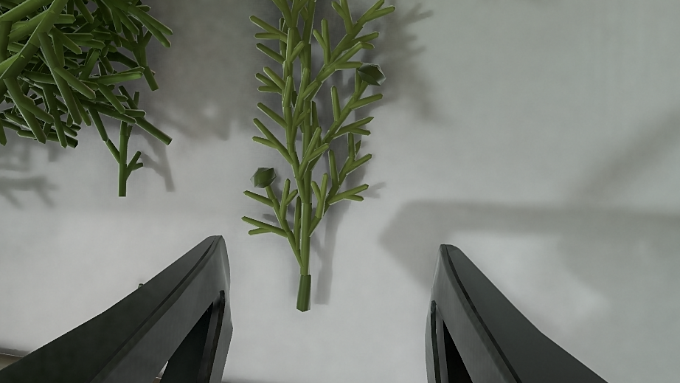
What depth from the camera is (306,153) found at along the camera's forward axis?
126 mm

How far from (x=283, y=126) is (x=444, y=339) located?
0.07 meters

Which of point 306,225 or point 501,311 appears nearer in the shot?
point 501,311

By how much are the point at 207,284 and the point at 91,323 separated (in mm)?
25

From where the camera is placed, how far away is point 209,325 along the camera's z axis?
9.6 centimetres

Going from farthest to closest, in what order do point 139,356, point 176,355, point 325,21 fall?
point 325,21, point 176,355, point 139,356

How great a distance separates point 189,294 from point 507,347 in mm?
52

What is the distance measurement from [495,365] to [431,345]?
0.04 m

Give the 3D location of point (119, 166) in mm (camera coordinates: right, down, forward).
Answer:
(-62, -7, 130)

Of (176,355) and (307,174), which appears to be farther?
(307,174)

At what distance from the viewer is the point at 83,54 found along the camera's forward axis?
115mm

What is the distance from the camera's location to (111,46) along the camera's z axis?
11.5 centimetres

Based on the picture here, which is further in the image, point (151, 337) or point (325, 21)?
point (325, 21)

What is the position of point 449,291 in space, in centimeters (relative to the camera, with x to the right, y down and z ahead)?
(2.0, 1.8, 8.4)

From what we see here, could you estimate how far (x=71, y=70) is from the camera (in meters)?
0.11

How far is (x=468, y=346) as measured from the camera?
71mm

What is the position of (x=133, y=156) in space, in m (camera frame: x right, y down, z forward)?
(-0.061, -0.010, 0.136)

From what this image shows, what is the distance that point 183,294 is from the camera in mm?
76

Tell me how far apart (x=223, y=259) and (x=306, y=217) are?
3.3cm

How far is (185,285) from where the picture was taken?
7.8 centimetres

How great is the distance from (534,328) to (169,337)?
56 millimetres

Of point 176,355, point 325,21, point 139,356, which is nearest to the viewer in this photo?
point 139,356

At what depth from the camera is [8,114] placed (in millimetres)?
116
